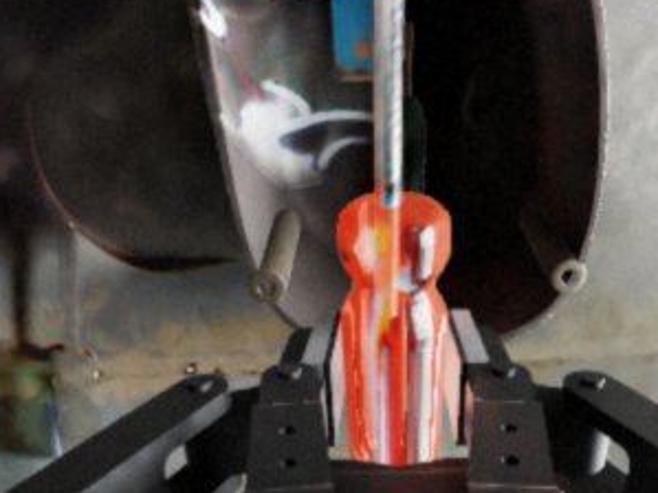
(1) distance camera the long orange screwdriver at (386,276)
a: 62 millimeters
b: 127 millimeters
c: 526 millimeters
d: 258 millimeters
Solution: b
(2) How far off is the spot at pixel (62,320) from whoever took this picture?
a: 83 millimeters
b: 284 millimeters
c: 154 millimeters
Solution: b
(3) dist the spot at pixel (245,227) to the long orange screwdriver at (386,276)?
a: 106 millimeters
b: 70 millimeters
c: 31 millimeters
d: 47 millimeters
Solution: b
(4) Tell me whether the spot at pixel (245,227) is closer to the camera than the spot at pixel (417,34).
a: No
b: Yes
Solution: b
